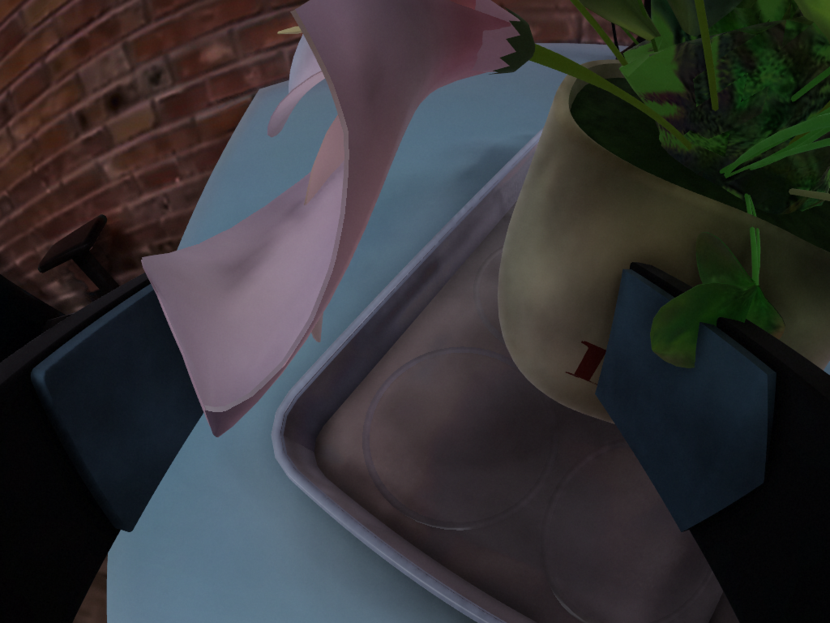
Prompt: The surface at (457, 297): how far in front of the fingers, along the direction the hand points? Round it. Reply in plain English.
Response: Along the tool axis, the surface at (457, 297) sits beyond the tool tip by 5 inches.

Prompt: If the gripper were to line up with the surface at (428, 186), would it shift left or right? Reply in plain English.
Response: With respect to the fingers, the surface at (428, 186) is located on the right.

Prompt: How far does the arm still need to advance before the fingertips are even with the surface at (428, 186)? Round it. Reply in plain English.
Response: The remaining forward travel before the fingers are even with the surface at (428, 186) is 9 inches.

Prompt: Which way should you move, and how far in each direction, so you point directly at the surface at (573, 92)? Round it. Reply in plain English.
Response: To center the surface at (573, 92) on the tool axis, the gripper moves 2 inches right and 2 inches up.

Prompt: do i go right to grab the surface at (457, 297)?
Response: yep

